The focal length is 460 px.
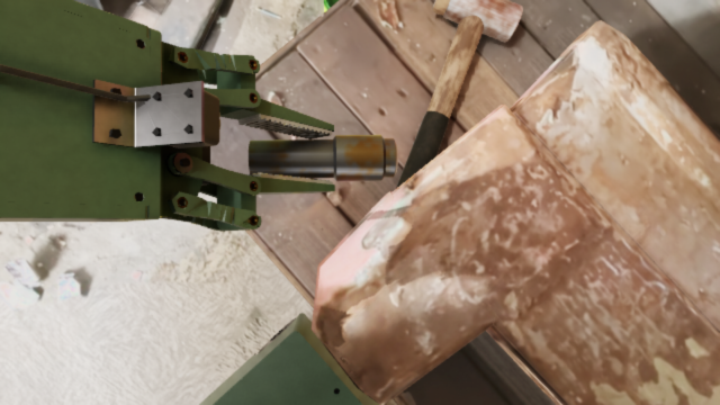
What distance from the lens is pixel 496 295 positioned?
0.381 metres

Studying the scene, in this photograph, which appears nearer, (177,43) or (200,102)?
(200,102)

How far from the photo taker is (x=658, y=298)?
0.404m

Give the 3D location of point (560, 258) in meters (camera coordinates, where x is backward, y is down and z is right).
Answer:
(-0.396, 0.048, 0.173)

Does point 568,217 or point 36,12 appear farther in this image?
point 568,217

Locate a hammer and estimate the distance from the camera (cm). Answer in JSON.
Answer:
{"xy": [479, 17], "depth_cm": 57.0}

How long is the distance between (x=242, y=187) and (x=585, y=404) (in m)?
0.328

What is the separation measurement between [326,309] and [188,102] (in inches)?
8.52

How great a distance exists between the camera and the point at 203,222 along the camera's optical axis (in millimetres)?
273

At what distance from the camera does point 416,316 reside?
0.373 m

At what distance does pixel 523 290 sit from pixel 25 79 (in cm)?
36.0

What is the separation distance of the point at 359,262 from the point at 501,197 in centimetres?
13.6

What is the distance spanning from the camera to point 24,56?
177mm

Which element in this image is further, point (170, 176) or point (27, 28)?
point (170, 176)

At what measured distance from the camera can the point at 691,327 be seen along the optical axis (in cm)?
40.4

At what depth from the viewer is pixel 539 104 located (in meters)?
0.423

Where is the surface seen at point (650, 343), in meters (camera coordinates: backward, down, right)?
(-0.395, 0.122, 0.251)

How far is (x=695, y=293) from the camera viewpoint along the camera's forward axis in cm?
41.3
